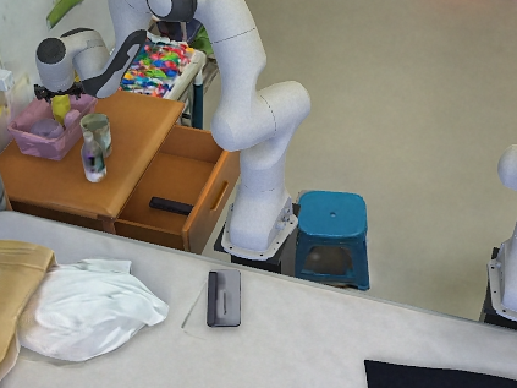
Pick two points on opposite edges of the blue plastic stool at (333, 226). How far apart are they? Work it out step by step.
Physical size ≈ 28.5 cm
Edges: (332, 281), (334, 192)
Apparent size = √((334 − 332)² + (281 − 192)²) = 89 px
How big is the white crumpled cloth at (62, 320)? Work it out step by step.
Physical size ≈ 28.0 cm
Edges: (22, 346), (134, 276)
Apparent size = √((134 − 22)² + (346 − 276)²) = 132 px
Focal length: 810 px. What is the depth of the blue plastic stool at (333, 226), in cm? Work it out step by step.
Distance from the camera = focal length × physical size ÷ apparent size = 810 × 28.5 ÷ 89 = 259.4 cm
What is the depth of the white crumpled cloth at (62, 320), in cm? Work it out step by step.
Distance from the camera = focal length × physical size ÷ apparent size = 810 × 28.0 ÷ 132 = 171.8 cm
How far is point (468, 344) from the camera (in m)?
1.860
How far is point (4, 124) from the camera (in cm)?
231.0
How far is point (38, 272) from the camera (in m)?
1.849
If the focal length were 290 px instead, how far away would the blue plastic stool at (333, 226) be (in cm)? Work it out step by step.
Distance from the camera = focal length × physical size ÷ apparent size = 290 × 28.5 ÷ 89 = 92.9 cm
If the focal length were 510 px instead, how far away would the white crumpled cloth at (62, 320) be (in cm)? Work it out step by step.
Distance from the camera = focal length × physical size ÷ apparent size = 510 × 28.0 ÷ 132 = 108.2 cm
